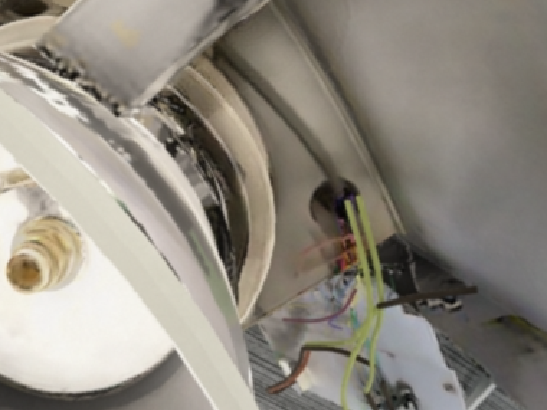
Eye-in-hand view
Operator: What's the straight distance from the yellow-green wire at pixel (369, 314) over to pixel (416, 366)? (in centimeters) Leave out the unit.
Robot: 9.3
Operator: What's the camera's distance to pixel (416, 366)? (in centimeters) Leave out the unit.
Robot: 29.3
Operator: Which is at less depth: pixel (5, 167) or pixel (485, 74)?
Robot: pixel (485, 74)
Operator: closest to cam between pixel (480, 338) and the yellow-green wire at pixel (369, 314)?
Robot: pixel (480, 338)
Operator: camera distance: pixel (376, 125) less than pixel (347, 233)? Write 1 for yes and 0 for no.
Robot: 1
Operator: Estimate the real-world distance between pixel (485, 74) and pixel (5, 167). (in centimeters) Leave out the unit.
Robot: 18.4
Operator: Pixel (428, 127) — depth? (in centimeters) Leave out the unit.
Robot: 16.7
